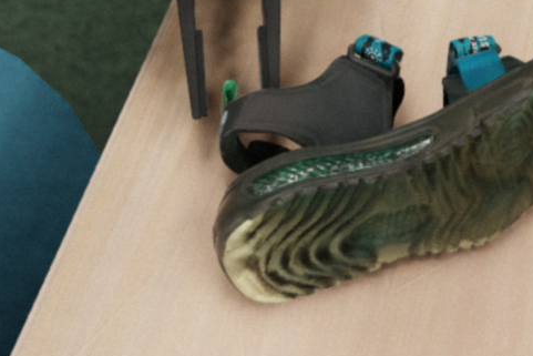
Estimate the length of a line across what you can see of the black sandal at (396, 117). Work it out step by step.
Physical size ≈ 10.5 cm
Endpoints: (373, 36), (436, 252)
Size in pixels = √((436 − 373)² + (252 − 36)²) = 225 px
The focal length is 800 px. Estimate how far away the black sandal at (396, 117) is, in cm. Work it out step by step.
Depth = focal length × physical size / size in pixels = 800 × 10.5 / 225 = 37.3 cm
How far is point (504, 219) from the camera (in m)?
0.379
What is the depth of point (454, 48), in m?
0.369
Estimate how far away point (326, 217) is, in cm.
33.4
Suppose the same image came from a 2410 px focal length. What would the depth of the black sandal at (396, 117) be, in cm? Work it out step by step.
Depth = focal length × physical size / size in pixels = 2410 × 10.5 / 225 = 112.5 cm
